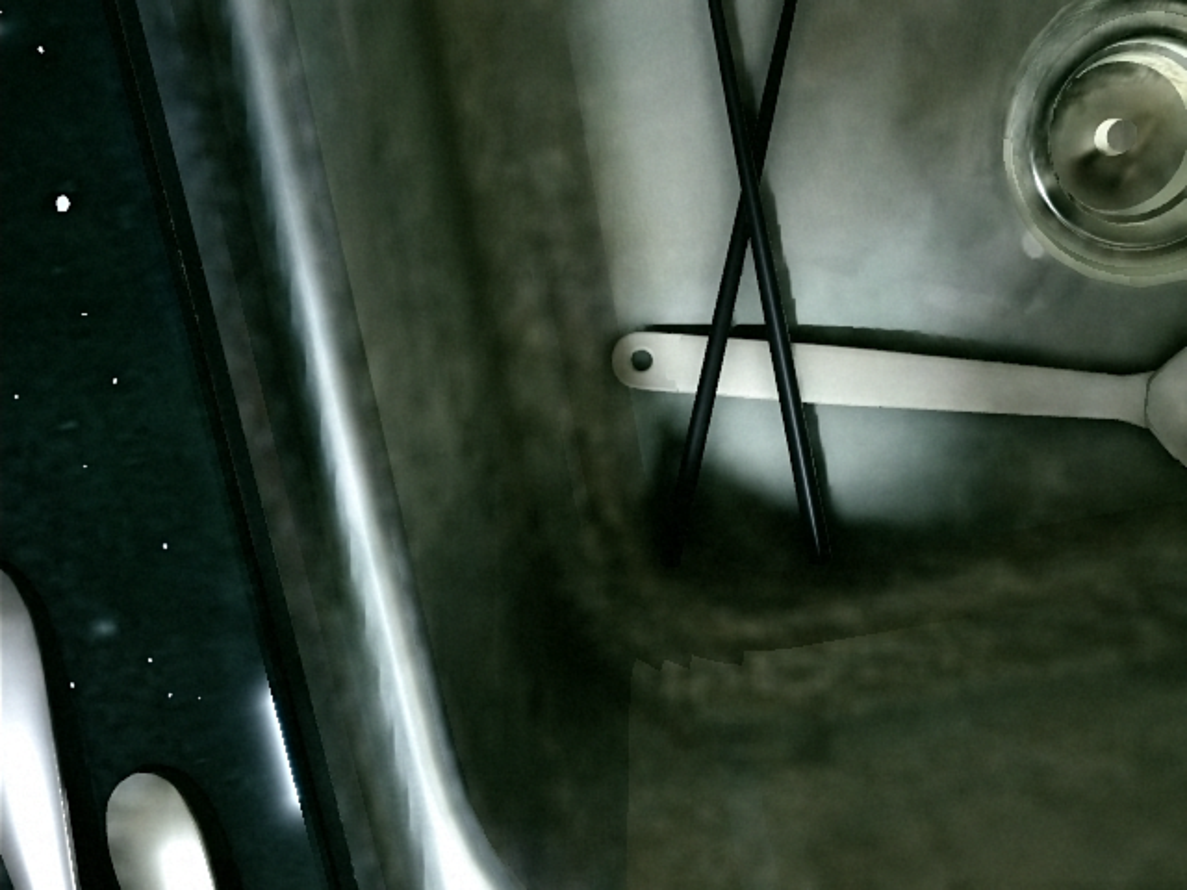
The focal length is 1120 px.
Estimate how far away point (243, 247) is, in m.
0.21
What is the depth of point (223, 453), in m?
0.19
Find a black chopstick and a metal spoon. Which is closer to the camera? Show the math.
Black chopstick: pixel (816, 549), depth ≈ 39.8 cm
Metal spoon: pixel (164, 826), depth ≈ 19.5 cm
Comparison: 19.5 < 39.8
Closer: metal spoon
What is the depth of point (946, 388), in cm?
39.6
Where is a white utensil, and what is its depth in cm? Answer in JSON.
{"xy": [826, 382], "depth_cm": 39.5}
